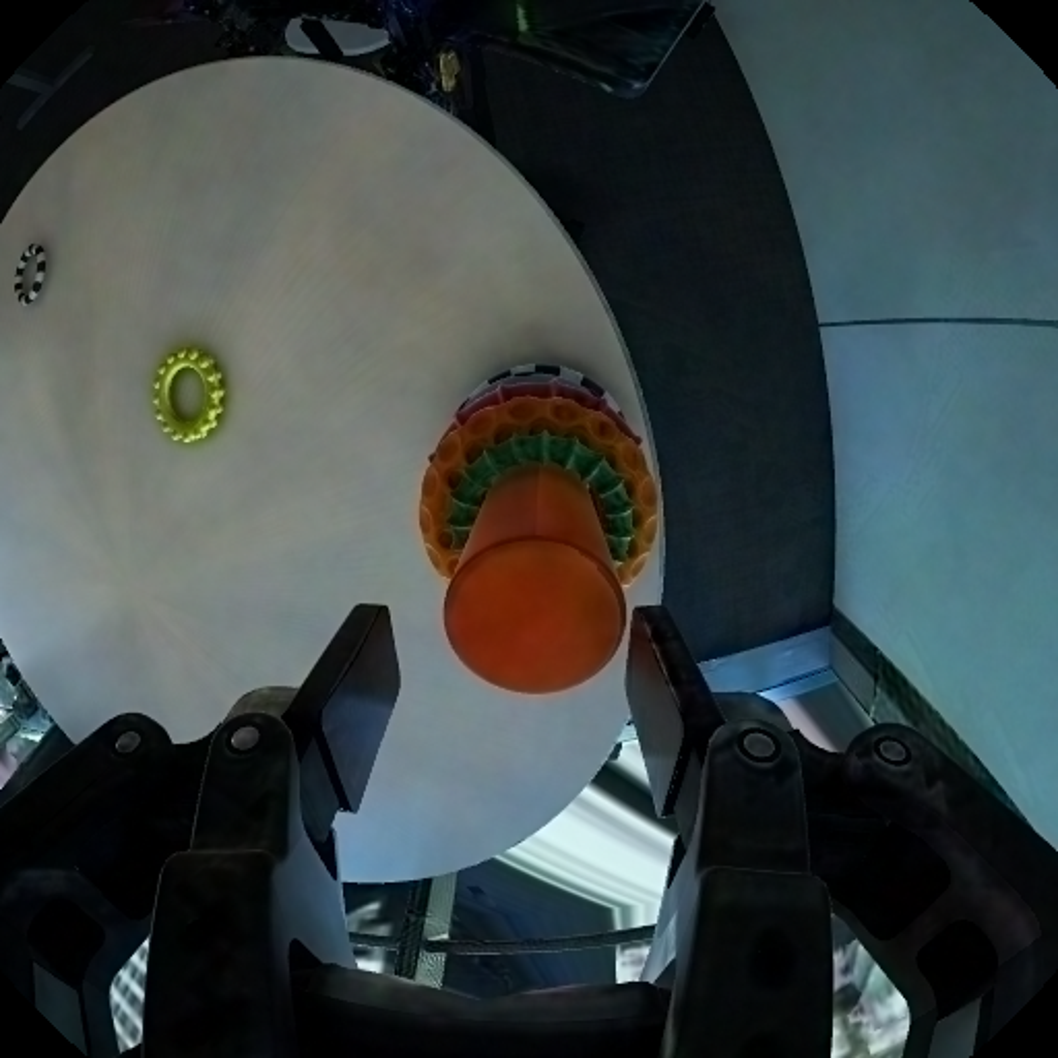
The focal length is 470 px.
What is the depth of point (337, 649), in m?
0.074
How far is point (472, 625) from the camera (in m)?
0.099
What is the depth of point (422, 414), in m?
0.274
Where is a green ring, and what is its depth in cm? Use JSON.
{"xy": [492, 459], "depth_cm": 14.8}
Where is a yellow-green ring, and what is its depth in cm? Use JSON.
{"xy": [205, 364], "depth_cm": 25.2}
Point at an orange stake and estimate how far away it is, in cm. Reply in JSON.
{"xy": [534, 616], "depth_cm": 9.8}
